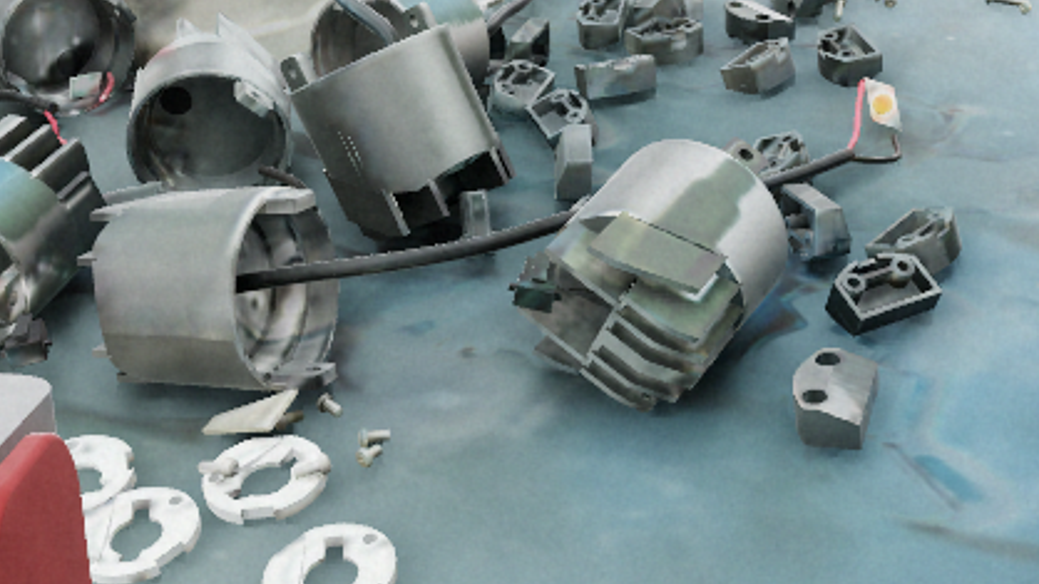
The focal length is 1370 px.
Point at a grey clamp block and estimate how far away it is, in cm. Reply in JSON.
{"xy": [761, 65], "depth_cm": 42.1}
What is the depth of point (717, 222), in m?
0.288
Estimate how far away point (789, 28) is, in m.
0.454
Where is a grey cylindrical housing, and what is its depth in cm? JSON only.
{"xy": [411, 150], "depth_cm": 33.9}
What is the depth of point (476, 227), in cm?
34.3
